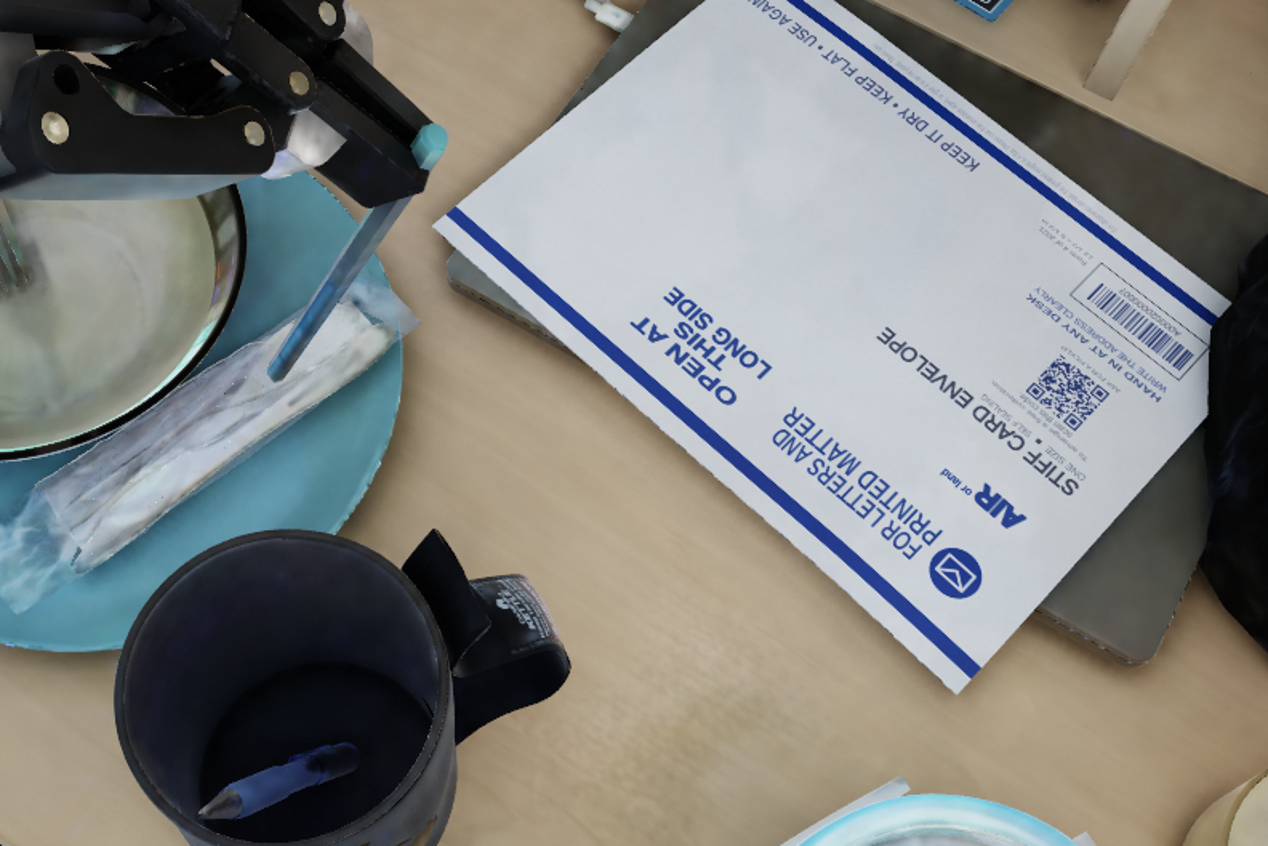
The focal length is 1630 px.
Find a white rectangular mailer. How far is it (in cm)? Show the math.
Location: (854, 287)
Opposite edges: (616, 73), (1115, 518)
Size in pixels = √((1115 - 616)² + (518 - 73)²) = 669 px
Real size ≈ 31.6 cm
Distance from the camera = focal length · real size / size in pixels = 1630 · 31.6 / 669 = 77.0 cm
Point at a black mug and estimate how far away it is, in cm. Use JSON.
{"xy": [301, 622], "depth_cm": 60.3}
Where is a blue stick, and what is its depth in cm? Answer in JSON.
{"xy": [377, 217], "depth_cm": 40.2}
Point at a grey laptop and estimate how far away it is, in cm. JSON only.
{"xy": [1219, 228], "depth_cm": 78.8}
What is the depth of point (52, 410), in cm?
72.0
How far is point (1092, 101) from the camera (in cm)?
81.8
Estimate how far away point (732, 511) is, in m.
0.73
